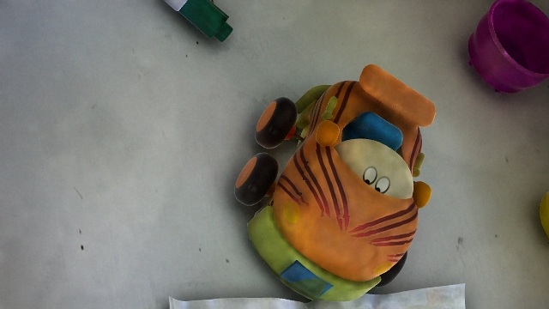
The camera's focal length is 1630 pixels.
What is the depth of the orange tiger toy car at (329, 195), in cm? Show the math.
Real size ≈ 12.9 cm
Opposite edges: (293, 290), (379, 67)
Size in the image = √((379 - 293)² + (290 - 67)²) = 239 px
Depth = focal length × real size / size in the image = 1630 × 12.9 / 239 = 88.0 cm
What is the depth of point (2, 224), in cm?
77.2
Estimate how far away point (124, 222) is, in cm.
81.1
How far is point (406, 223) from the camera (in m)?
0.837
